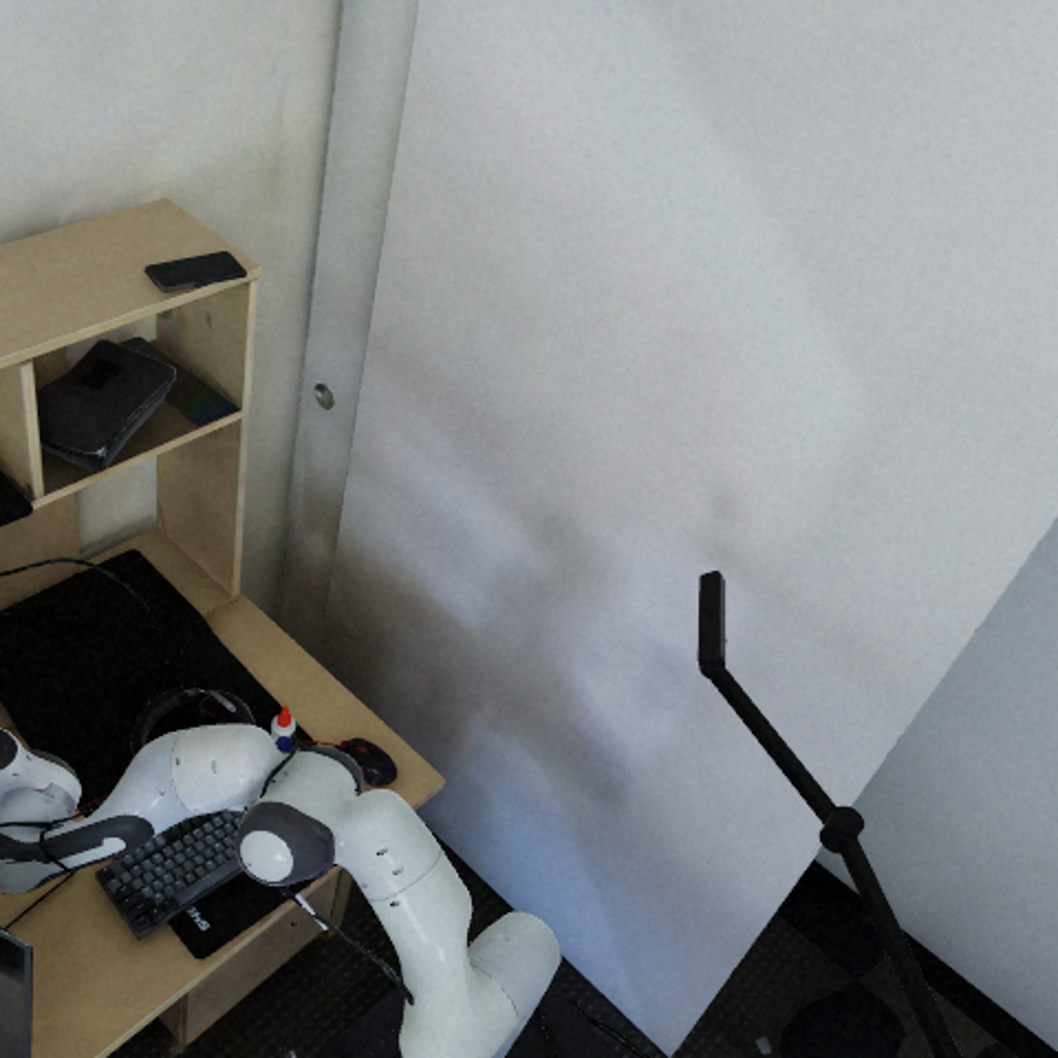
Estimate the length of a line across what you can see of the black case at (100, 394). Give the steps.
Actual size ≈ 21.5 cm
Opposite edges: (50, 453), (138, 352)
Size in pixels = sqrt((138 - 50)^2 + (453 - 352)^2) = 134 px
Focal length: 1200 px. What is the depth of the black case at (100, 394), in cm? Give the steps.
Depth = focal length * actual size / size in pixels = 1200 * 21.5 / 134 = 192.5 cm
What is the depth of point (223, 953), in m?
1.887
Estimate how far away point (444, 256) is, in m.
2.107
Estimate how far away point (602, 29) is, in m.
1.698
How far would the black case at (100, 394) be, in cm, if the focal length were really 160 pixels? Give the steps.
Depth = focal length * actual size / size in pixels = 160 * 21.5 / 134 = 25.7 cm
